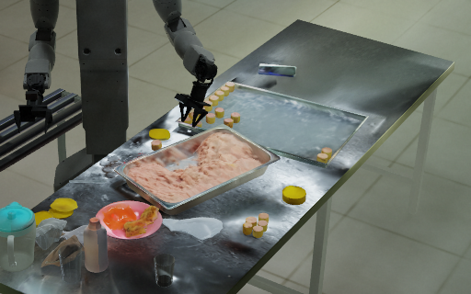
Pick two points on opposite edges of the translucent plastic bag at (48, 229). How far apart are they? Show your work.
Physical size ~ 10.6 cm
Edge pixels: (41, 247), (54, 217)
Apparent size = sqrt((54 - 41)**2 + (247 - 217)**2) = 33 px
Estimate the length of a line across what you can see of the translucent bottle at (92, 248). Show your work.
Physical size ~ 7.1 cm
Edge pixels: (84, 249), (107, 248)
Apparent size = sqrt((107 - 84)**2 + (249 - 248)**2) = 23 px
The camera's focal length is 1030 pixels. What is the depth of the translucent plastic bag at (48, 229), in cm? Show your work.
Depth = focal length * physical size / apparent size = 1030 * 10.6 / 33 = 330.8 cm
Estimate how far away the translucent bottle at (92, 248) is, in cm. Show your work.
Depth = focal length * physical size / apparent size = 1030 * 7.1 / 23 = 318.0 cm
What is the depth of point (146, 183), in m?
3.641
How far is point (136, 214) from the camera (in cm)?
352.0
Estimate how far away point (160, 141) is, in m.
3.911
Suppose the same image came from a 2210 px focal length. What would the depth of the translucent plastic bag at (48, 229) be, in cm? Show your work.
Depth = focal length * physical size / apparent size = 2210 * 10.6 / 33 = 709.9 cm
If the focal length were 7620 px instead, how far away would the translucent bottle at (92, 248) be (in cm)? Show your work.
Depth = focal length * physical size / apparent size = 7620 * 7.1 / 23 = 2352.3 cm
